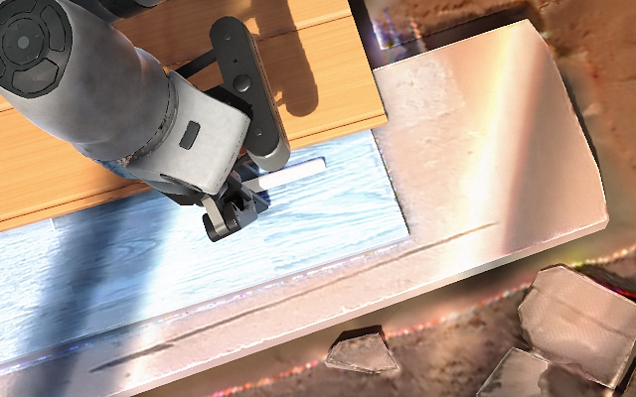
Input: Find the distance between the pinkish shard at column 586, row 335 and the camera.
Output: Around 1.64 m
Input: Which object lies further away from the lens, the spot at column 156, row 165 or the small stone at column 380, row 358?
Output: The small stone at column 380, row 358
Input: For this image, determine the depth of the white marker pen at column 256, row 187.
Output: Around 1.61 m
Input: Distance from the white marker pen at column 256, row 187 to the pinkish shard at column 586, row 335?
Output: Around 0.31 m
